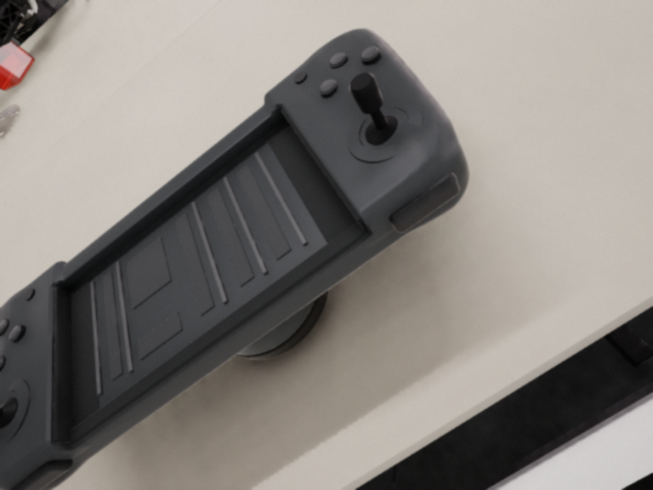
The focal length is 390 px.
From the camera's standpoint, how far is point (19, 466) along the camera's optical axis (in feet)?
0.414

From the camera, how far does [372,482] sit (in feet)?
2.664

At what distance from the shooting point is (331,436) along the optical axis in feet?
0.478

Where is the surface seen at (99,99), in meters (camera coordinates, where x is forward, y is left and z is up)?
(0.386, 0.224, 0.144)

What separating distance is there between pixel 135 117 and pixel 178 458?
278 mm

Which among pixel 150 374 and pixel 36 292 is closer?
pixel 150 374

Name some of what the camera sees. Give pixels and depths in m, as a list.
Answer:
- dark grey game controller (361,190): 0.112 m

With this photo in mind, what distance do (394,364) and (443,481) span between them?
30.16 inches

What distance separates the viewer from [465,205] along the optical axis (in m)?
0.163

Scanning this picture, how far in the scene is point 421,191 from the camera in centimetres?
10.9

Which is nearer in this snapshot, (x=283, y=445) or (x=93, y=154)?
(x=283, y=445)

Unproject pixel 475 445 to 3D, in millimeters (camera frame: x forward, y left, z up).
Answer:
(761, -291, -391)

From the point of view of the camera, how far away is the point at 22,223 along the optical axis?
342 millimetres

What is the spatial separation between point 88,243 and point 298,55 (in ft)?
0.654

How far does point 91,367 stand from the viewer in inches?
5.59

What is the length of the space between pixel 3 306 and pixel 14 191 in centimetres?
27.7

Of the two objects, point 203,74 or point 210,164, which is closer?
point 210,164

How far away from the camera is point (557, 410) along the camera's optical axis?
729mm
